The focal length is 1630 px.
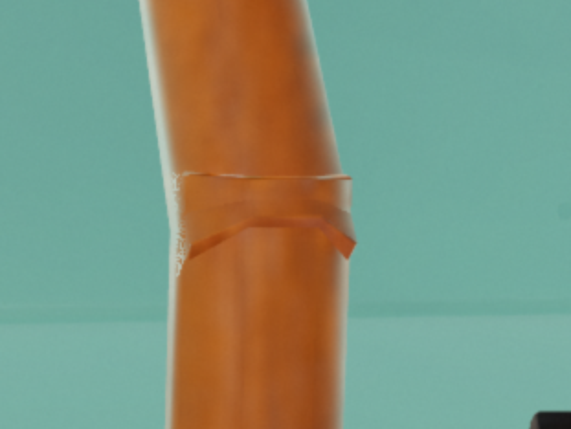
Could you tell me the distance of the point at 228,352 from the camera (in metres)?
0.130

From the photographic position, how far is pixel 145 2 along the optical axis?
0.147 meters

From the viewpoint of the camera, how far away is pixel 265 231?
129 mm

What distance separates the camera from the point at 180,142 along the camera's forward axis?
0.134m

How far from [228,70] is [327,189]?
13 mm

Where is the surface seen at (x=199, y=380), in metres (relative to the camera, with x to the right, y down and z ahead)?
(-0.007, 0.013, 0.131)

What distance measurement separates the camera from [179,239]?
0.437ft

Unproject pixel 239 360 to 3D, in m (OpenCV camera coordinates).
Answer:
(-0.004, 0.012, 0.129)

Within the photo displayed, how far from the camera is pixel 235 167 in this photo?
5.12 inches

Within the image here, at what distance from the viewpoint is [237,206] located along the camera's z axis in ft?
0.421

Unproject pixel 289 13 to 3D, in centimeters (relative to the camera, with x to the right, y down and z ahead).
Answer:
(0.0, -1.7, 14.1)

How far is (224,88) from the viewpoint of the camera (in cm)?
13.4

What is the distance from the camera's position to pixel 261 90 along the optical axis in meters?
0.135

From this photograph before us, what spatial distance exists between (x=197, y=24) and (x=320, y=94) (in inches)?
0.48
